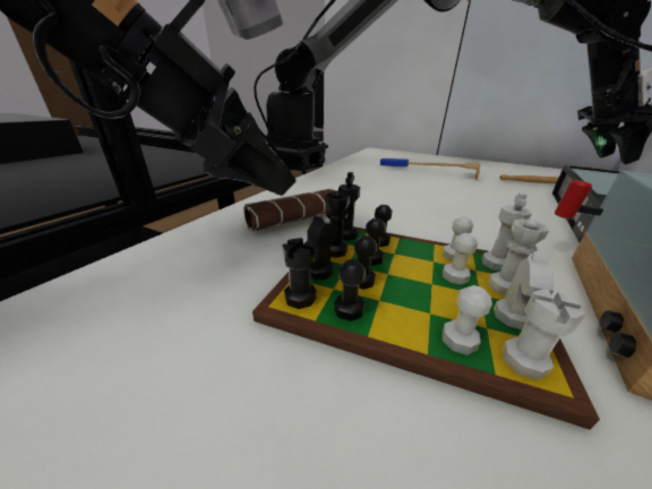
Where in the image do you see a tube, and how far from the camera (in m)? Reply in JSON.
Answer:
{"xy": [315, 204], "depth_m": 0.334}

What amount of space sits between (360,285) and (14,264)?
34.7 centimetres

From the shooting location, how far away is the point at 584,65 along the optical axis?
1.806ft

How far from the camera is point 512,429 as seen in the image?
0.420 feet

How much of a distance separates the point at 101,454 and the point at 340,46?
575mm

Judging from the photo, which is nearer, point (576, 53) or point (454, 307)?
point (454, 307)

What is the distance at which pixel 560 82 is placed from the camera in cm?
57.8

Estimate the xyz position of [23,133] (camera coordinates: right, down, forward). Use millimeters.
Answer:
(-582, -216, 530)

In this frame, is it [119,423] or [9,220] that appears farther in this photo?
[9,220]

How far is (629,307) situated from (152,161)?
0.720 metres

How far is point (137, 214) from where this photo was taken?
37.4 cm

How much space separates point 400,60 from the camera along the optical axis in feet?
2.330

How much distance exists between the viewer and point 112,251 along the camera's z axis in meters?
0.689

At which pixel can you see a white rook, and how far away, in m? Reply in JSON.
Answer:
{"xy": [535, 334], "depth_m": 0.134}

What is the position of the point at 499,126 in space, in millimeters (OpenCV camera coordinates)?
(450, -305, 665)

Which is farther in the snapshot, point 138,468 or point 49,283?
point 49,283

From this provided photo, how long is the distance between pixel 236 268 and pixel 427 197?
0.328 metres

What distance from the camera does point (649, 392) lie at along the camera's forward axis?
13.8 cm

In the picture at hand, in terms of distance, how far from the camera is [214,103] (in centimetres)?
18.3

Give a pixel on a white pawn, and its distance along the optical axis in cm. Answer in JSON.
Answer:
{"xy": [455, 273], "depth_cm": 21.1}
